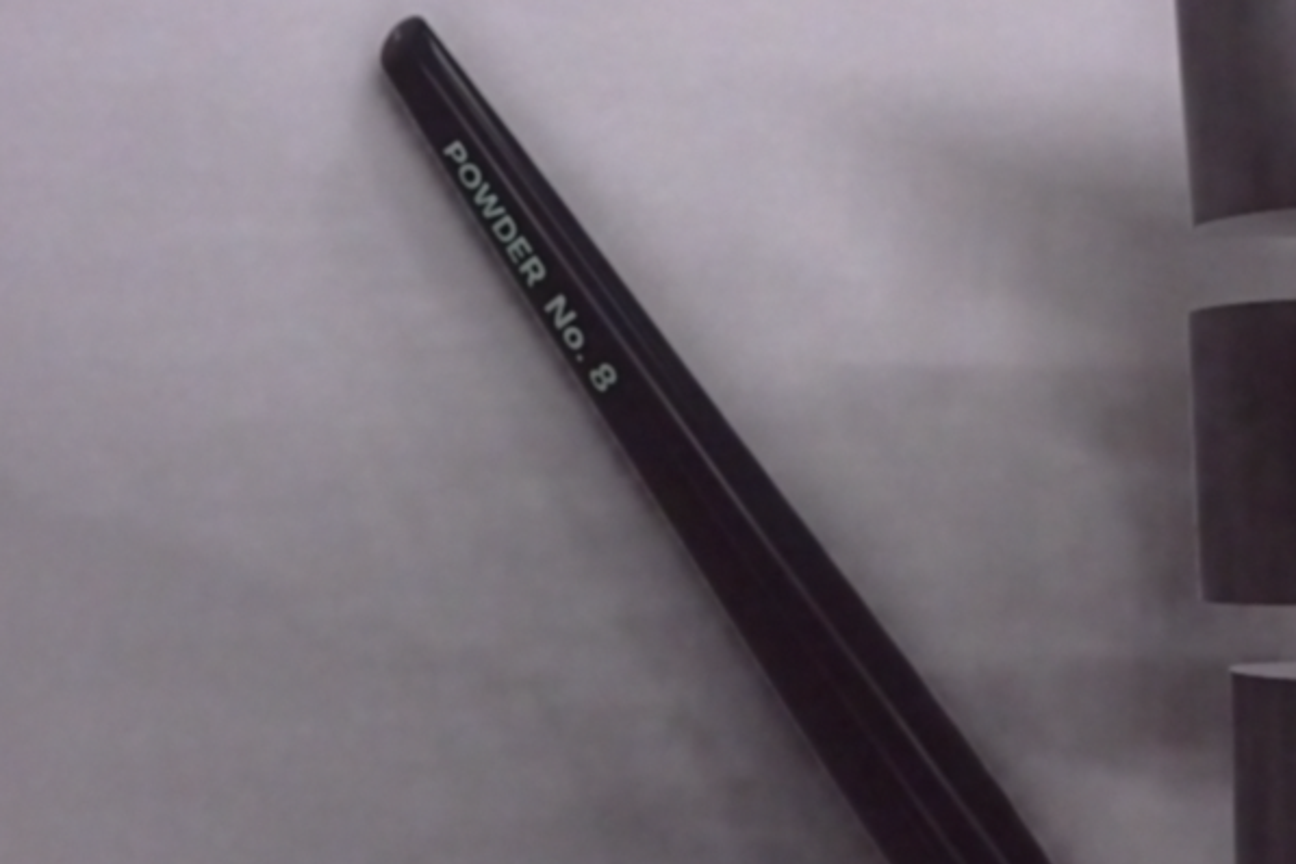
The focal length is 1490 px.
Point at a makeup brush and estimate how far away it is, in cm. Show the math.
Location: (808, 628)
Edges: (774, 690), (876, 617)
Apparent span = √((876 - 774)² + (690 - 617)²) = 125 px
Actual span ≈ 1.1 cm
Depth = focal length · actual span / apparent span = 1490 · 1.1 / 125 = 13.1 cm
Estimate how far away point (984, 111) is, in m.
0.15
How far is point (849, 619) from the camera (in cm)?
13.1
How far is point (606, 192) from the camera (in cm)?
14.1
